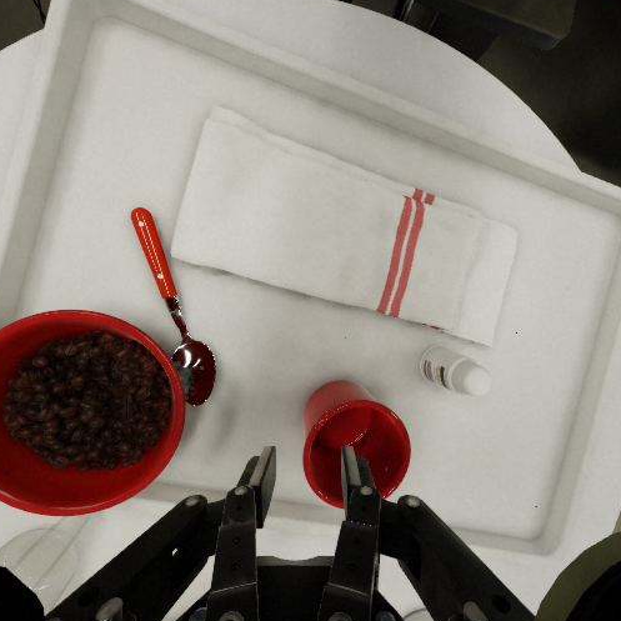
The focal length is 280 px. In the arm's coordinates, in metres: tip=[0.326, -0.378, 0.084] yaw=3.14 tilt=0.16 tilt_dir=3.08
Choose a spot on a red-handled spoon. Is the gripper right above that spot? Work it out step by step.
Red-handled spoon: at (200, 357)
Where the gripper would land: (295, 387)
Gap right in the image ≈ -0.095 m
Gap up in the image ≈ 0.036 m
Image right, in the arm's axes = (cos(yaw), sin(yaw)) = (cos(3.14), sin(3.14)) = (-1.000, 0.002)
Image up, in the arm's axes = (-sin(yaw), cos(yaw)) = (-0.002, -1.000)
Move = gap right × image right + gap up × image up = -0.095 × (-1.000, 0.002) + 0.036 × (-0.002, -1.000) = (0.095, -0.036) m
Target = tip + move = (0.326, -0.378) + (0.095, -0.036) = (0.421, -0.414) m
Length of the move = √(0.095² + (-0.036)²) = 0.102 m
Lined up (within 0.02 m)? 0.102 ≥ 0.02, so no
